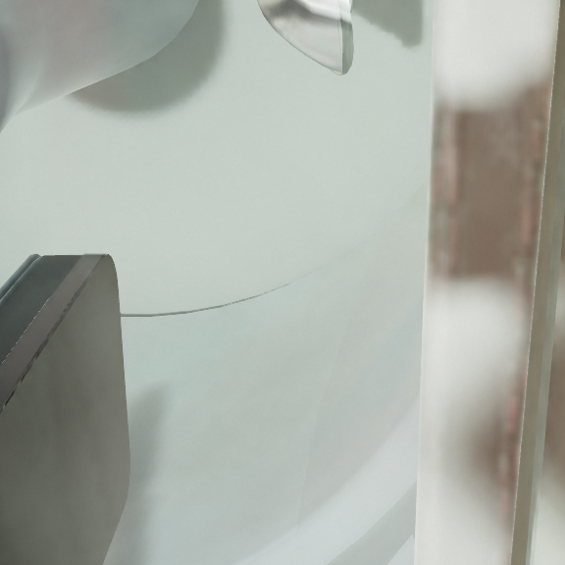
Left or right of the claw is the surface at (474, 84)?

Confirmed: right.

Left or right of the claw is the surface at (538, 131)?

Confirmed: right.

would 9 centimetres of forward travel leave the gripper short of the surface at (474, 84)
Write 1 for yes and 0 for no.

0

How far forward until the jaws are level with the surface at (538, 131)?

63 millimetres forward.

